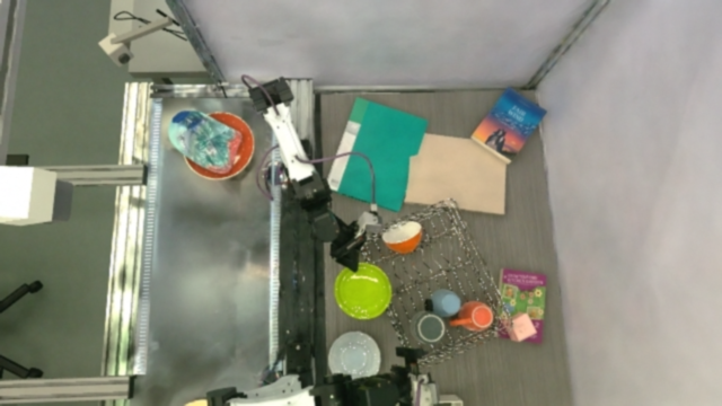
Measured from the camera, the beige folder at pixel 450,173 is one hundred fifty-two centimetres away.
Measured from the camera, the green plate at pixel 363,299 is one hundred twenty-nine centimetres away.
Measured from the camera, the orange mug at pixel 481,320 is one hundred thirty-one centimetres away.
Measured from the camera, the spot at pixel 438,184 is one hundred fifty-one centimetres away.
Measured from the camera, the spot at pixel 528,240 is one hundred forty-nine centimetres away.
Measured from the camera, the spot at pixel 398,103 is one hundred fifty-eight centimetres away.
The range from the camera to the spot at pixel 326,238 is one hundred eleven centimetres.
